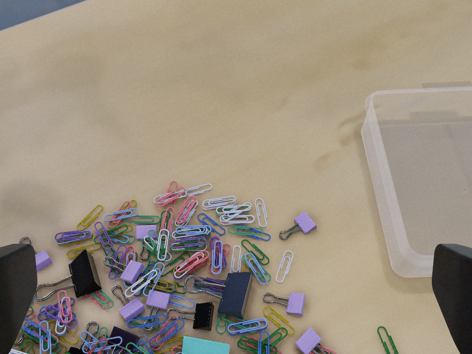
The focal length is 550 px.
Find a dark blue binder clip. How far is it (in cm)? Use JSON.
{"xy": [242, 281], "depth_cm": 40.4}
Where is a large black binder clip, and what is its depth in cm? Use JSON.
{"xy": [81, 280], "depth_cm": 41.4}
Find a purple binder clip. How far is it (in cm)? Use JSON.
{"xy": [135, 309], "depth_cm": 40.1}
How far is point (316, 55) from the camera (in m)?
0.571
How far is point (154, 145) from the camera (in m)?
0.504
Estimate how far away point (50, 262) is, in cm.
43.3
